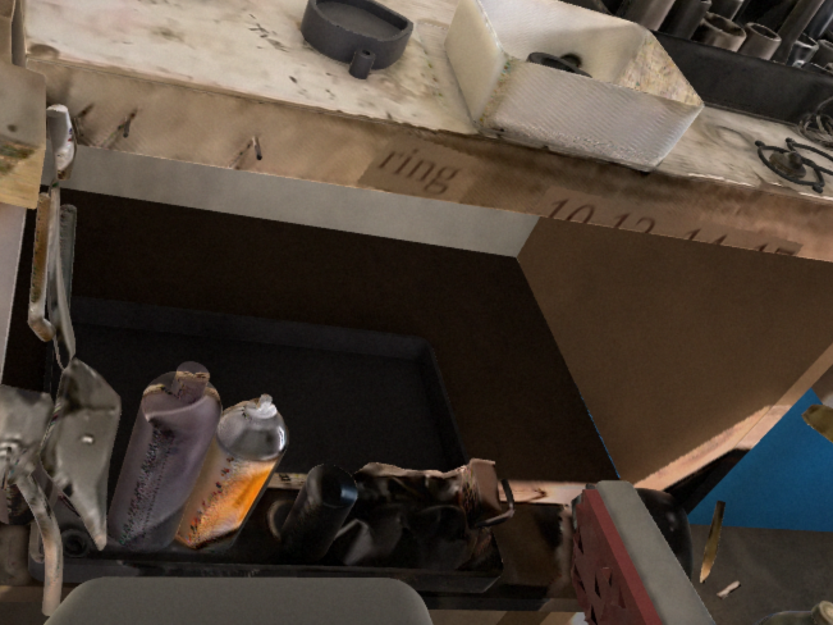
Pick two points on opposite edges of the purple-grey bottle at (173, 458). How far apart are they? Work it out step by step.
Physical size ≈ 5.3 cm
Edges: (128, 445), (202, 467)
Apparent size = sqrt((202 - 128)^2 + (467 - 445)^2) = 77 px
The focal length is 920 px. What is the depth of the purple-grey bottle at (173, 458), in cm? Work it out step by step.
Distance = focal length * physical size / apparent size = 920 * 5.3 / 77 = 63.3 cm
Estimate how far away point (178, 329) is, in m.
0.854
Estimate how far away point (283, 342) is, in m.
0.886
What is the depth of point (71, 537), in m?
0.659
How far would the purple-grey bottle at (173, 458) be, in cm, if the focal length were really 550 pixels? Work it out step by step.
Distance = focal length * physical size / apparent size = 550 * 5.3 / 77 = 37.9 cm
